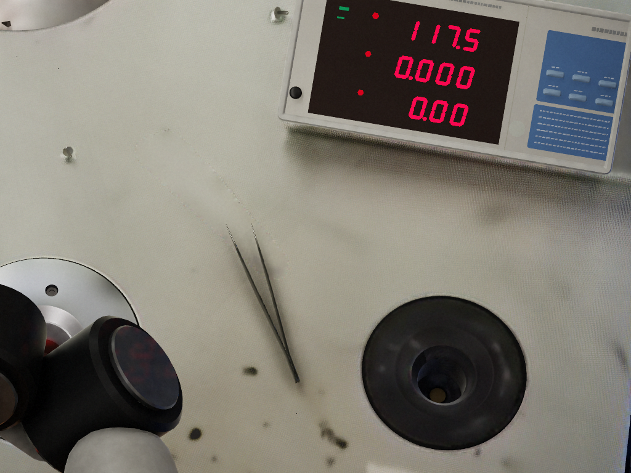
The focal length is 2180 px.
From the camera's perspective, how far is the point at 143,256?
1.336 m

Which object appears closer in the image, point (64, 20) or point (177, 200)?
point (177, 200)

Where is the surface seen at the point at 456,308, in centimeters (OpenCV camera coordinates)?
(8.6, 4.4, 133.2)

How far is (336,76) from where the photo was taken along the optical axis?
133.6cm

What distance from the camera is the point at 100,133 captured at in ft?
4.493

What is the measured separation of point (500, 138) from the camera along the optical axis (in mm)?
1336

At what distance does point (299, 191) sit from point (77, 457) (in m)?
0.381

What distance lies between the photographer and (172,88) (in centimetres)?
138.6

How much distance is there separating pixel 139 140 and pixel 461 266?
0.217 m

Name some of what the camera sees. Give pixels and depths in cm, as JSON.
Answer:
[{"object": "black tweezers", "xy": [290, 361], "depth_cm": 130.4}, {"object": "black test socket", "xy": [459, 396], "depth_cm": 135.1}]

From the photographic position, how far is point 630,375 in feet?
4.336

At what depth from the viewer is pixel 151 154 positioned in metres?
1.366

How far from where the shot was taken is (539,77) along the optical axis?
1335 millimetres

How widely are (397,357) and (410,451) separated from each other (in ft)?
0.197

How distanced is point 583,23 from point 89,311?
348mm

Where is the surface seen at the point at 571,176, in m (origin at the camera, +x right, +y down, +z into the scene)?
(0.162, -0.038, 1.377)

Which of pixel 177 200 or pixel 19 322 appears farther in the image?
pixel 177 200

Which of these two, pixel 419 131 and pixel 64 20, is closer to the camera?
pixel 419 131
